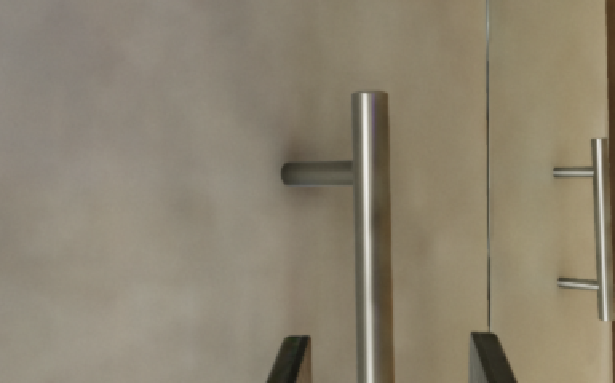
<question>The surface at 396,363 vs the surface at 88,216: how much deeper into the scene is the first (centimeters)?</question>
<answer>10.2</answer>
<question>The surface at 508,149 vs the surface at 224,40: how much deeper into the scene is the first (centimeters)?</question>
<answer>17.0</answer>
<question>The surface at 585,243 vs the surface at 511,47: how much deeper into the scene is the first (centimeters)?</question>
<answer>12.8</answer>
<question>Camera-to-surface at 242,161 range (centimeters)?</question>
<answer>18.0</answer>
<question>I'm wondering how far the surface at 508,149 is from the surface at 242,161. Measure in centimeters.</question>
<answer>21.8</answer>
